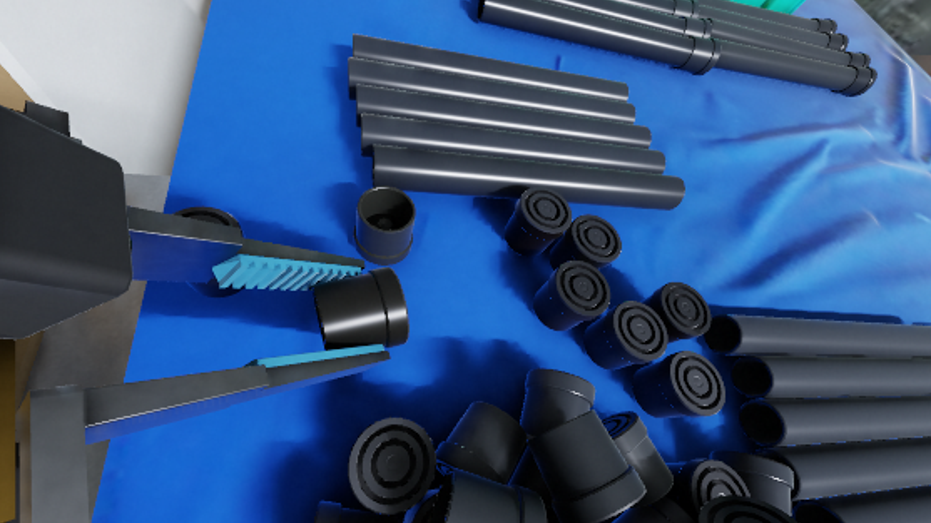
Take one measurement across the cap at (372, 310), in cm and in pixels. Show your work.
True size ≈ 3.1 cm
Endpoints: (319, 322), (405, 303)
Size in pixels = √((405 − 319)² + (322 − 303)²) = 88 px
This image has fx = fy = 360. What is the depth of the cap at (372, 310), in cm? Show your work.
Distance = focal length × true size / size in pixels = 360 × 3.1 / 88 = 12.7 cm
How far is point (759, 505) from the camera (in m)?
0.14
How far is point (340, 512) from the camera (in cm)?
12.8
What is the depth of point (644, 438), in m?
0.16
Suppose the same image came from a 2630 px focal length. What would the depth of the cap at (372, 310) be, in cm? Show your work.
Distance = focal length × true size / size in pixels = 2630 × 3.1 / 88 = 92.6 cm
